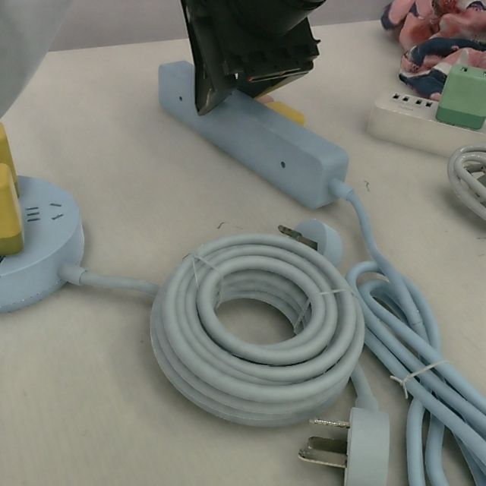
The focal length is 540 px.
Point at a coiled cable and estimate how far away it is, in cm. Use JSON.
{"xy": [252, 257], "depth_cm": 29.6}
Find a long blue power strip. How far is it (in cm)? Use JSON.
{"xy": [285, 148], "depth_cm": 41.2}
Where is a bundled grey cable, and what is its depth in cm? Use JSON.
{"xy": [465, 153], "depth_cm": 41.8}
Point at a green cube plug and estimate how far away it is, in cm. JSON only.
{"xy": [468, 80], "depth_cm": 45.7}
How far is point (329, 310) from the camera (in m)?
0.276
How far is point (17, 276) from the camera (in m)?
0.297
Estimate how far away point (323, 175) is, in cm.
39.1
